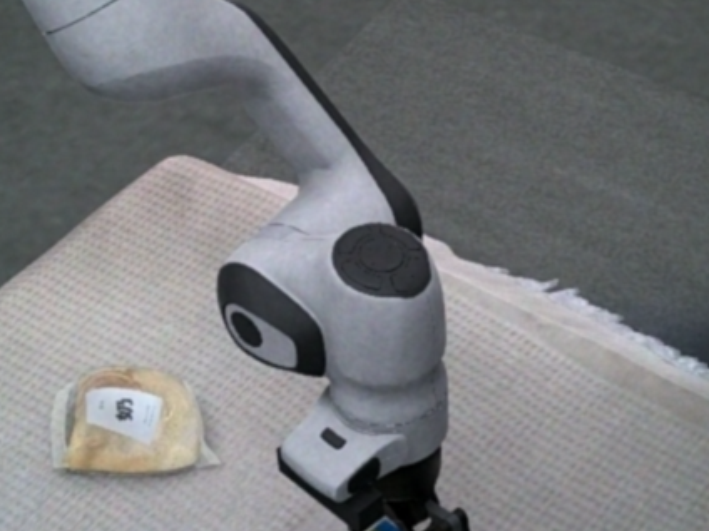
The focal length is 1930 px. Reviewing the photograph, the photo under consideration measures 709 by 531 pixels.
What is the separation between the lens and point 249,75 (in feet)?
4.62

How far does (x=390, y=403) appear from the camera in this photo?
4.595ft

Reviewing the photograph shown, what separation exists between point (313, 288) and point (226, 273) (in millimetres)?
82

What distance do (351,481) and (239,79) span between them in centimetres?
30.5

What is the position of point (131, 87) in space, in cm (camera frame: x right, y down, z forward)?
(-15.6, -12.5, 134.9)

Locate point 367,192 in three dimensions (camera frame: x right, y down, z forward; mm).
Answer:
(9, -55, 1455)

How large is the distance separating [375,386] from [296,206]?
6.21 inches

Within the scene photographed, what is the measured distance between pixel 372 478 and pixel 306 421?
65mm

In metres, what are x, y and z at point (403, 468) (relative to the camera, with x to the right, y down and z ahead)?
(0.037, 0.152, 1.454)

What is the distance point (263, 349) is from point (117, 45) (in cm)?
25.1

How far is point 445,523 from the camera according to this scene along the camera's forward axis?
1476mm

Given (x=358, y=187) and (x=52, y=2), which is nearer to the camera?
(x=52, y=2)

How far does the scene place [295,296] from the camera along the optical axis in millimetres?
1386

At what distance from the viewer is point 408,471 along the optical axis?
4.785 feet

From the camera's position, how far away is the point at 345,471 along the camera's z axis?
140.9 cm

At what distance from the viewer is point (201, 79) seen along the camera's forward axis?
4.507 ft

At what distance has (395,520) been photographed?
150.9 cm

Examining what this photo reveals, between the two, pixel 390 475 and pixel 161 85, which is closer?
pixel 161 85

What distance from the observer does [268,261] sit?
1.40 metres

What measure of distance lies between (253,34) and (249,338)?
0.731ft
